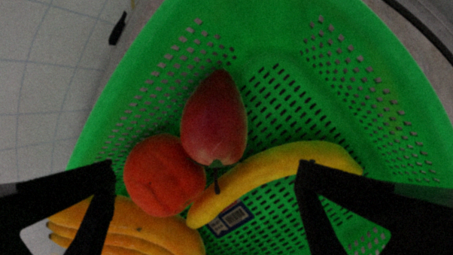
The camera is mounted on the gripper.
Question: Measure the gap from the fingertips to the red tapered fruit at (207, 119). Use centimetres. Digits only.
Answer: 6.3

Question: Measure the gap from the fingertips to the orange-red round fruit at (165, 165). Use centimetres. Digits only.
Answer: 7.7

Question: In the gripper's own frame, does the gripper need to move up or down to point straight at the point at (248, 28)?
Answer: up

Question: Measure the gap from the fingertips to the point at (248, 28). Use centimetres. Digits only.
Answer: 11.1

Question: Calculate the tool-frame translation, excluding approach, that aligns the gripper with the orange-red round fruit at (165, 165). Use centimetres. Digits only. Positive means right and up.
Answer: (-3.1, -3.3)

